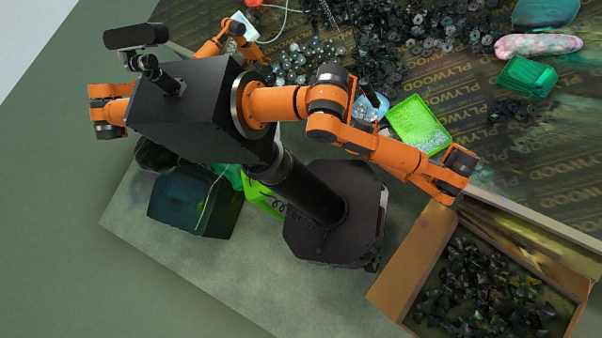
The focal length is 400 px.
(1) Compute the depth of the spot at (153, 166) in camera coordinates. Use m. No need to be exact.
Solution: About 2.8 m from the camera.
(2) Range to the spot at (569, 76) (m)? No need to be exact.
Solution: Depth: 1.4 m.
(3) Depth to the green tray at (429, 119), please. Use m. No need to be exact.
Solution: It's about 1.5 m away.
